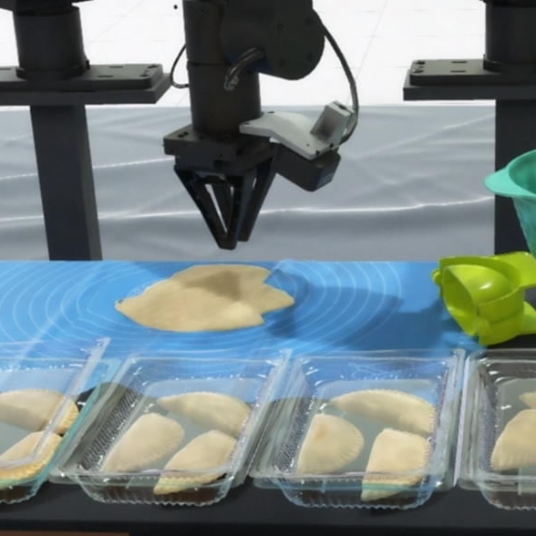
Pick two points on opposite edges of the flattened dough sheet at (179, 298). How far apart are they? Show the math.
Physical size ~ 14.0 cm
Edges: (117, 300), (289, 295)
Apparent size = sqrt((289 - 117)**2 + (300 - 295)**2) = 172 px
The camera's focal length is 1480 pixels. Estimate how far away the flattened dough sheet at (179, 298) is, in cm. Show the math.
Depth = focal length * physical size / apparent size = 1480 * 14.0 / 172 = 120.5 cm
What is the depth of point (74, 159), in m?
1.42
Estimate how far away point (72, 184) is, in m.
1.43
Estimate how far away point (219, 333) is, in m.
1.13
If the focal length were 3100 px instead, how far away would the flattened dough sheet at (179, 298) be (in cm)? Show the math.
Depth = focal length * physical size / apparent size = 3100 * 14.0 / 172 = 252.3 cm
